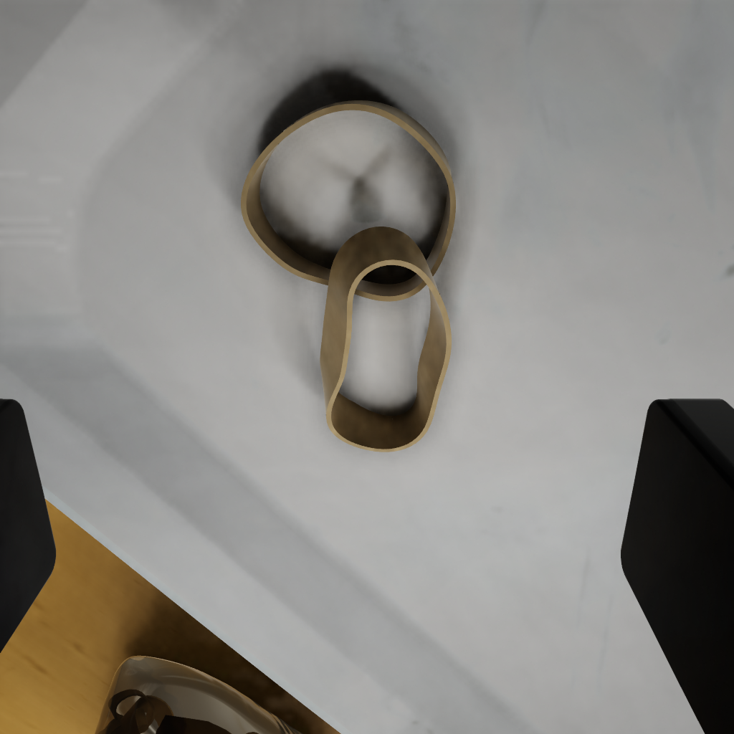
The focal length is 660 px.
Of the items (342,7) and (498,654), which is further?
(498,654)

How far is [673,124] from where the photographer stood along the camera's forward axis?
0.134 metres

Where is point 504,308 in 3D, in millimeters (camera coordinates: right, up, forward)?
(31, 13, 149)

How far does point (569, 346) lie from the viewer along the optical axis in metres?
0.153

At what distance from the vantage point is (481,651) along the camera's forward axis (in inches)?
7.44

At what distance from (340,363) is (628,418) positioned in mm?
74

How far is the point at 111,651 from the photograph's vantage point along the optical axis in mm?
395

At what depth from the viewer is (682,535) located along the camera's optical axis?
0.060 metres

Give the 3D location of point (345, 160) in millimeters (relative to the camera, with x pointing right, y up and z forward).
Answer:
(-4, 43, 137)

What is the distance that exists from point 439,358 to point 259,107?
63 millimetres

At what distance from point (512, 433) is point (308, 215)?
0.071m

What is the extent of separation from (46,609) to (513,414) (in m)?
0.339

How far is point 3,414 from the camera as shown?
2.50 inches

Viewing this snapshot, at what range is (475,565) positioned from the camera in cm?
17.7

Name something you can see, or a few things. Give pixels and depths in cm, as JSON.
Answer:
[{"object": "tan rubber bands", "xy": [259, 229], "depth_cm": 13.5}, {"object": "tan rubber band", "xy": [345, 423], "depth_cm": 15.2}]

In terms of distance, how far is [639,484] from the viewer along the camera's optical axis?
0.069 meters
